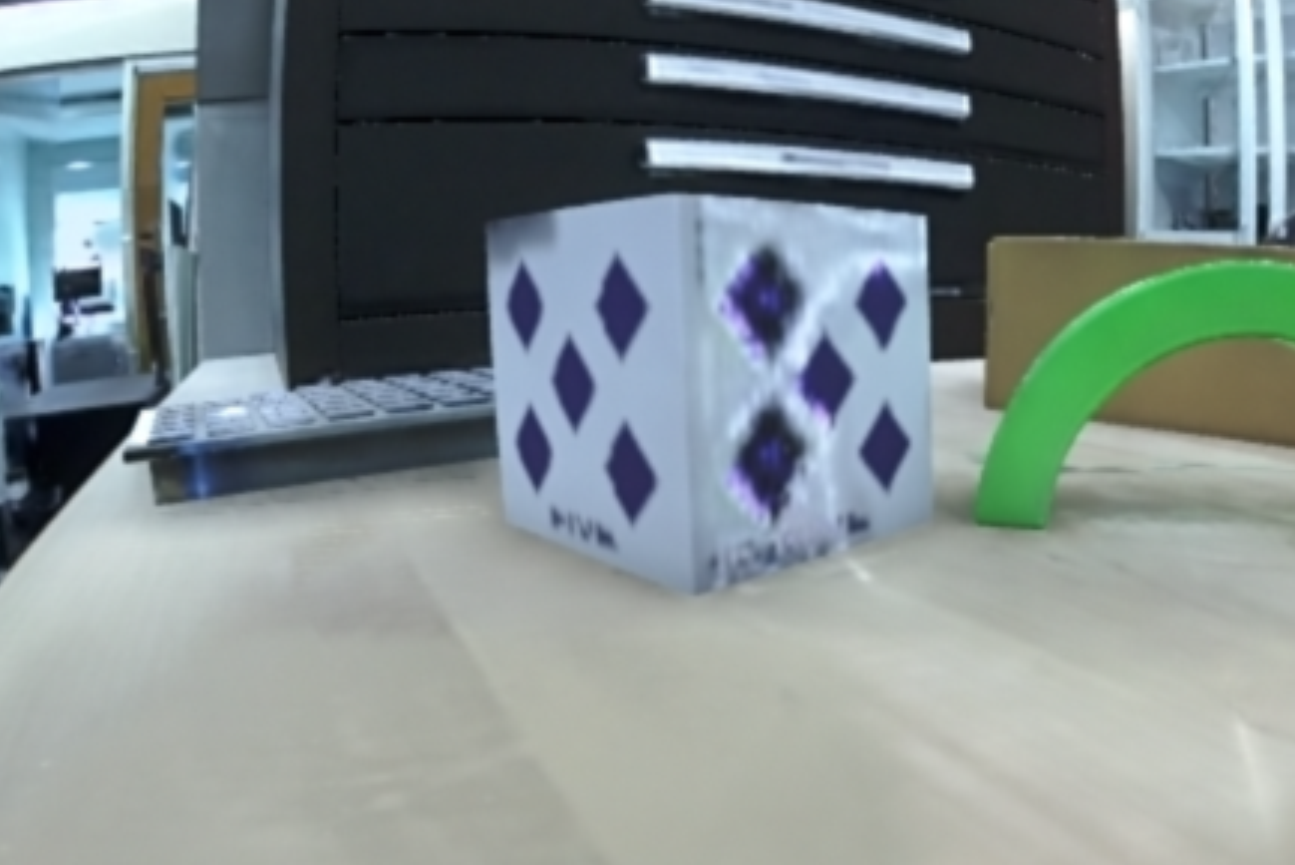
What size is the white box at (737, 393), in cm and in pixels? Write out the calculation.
Physical size: about 10.8 cm
Edge pixels: (496, 399), (929, 389)
Apparent size = sqrt((929 - 496)^2 + (399 - 389)^2) = 433 px
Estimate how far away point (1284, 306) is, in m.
0.19
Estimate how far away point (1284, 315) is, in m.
0.19
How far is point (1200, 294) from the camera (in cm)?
19.2
